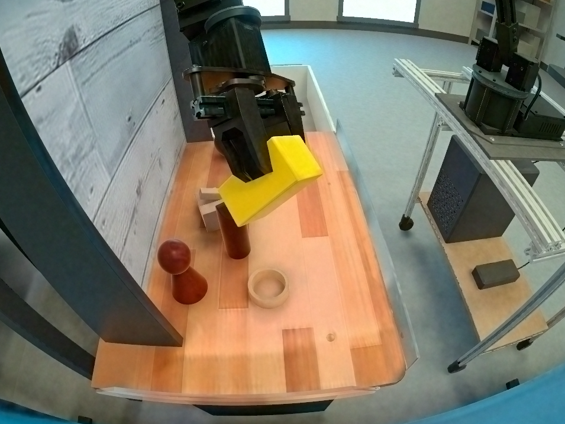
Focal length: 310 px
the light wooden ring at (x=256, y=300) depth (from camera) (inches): 11.1
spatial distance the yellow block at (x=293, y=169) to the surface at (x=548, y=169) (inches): 75.1
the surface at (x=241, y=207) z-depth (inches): 7.7
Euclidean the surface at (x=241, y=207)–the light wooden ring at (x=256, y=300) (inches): 4.8
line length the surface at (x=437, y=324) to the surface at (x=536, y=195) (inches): 24.4
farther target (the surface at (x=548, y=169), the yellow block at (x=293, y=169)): surface at (x=548, y=169)
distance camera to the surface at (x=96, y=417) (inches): 23.9
